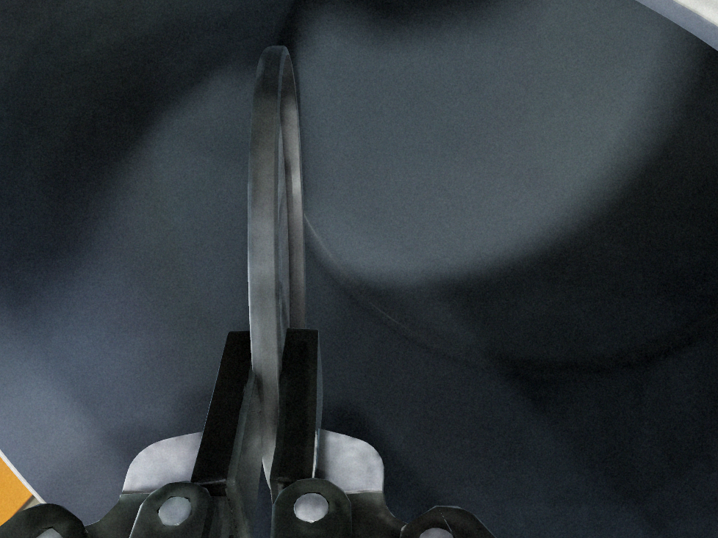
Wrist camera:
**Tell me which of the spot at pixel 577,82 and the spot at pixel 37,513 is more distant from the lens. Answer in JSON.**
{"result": "spot at pixel 577,82"}

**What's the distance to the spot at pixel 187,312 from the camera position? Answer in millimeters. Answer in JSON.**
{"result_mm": 212}

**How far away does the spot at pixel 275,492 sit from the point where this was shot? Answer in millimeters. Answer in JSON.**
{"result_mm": 114}

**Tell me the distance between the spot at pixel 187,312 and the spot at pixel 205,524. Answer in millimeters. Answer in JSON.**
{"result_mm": 116}

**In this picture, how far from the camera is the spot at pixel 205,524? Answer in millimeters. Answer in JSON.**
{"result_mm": 102}

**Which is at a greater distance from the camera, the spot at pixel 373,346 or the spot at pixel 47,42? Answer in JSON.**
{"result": "spot at pixel 373,346"}

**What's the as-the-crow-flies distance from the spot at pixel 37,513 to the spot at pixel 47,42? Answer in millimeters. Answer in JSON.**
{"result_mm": 76}

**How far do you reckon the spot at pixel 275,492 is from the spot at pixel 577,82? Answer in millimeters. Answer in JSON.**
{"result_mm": 137}

